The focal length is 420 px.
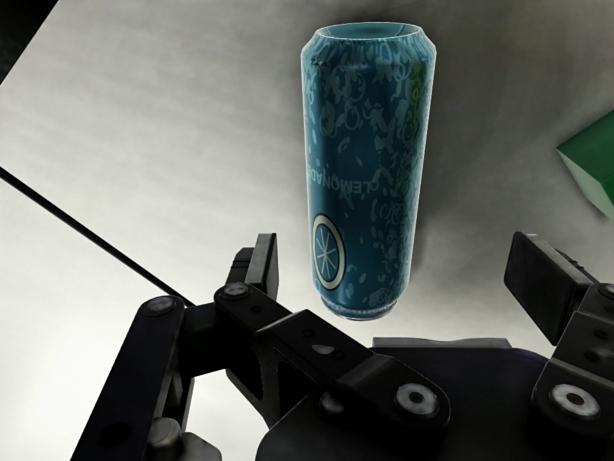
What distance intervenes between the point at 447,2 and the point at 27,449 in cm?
58.7

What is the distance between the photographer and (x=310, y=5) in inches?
8.70

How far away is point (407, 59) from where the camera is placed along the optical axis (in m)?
0.178

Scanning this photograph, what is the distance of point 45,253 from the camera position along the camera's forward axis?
31.4 cm

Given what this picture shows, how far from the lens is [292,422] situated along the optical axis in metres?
0.073

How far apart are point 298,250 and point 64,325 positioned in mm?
217

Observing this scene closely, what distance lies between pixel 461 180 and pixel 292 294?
0.153m

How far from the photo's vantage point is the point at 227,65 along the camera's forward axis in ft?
0.782

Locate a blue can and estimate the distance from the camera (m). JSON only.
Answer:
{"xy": [376, 141], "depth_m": 0.195}

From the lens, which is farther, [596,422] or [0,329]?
[0,329]

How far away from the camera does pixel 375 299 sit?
25.1 centimetres

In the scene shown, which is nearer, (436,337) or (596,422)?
(596,422)

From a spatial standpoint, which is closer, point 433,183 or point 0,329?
point 433,183

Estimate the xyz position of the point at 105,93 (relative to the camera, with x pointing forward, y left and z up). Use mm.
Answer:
(248, 120, 81)

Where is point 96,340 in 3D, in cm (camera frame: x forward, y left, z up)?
(36.7, 18.5, -9.7)

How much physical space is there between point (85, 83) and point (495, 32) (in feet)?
0.768

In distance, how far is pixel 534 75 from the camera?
24.0 cm

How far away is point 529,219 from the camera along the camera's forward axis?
0.294 m
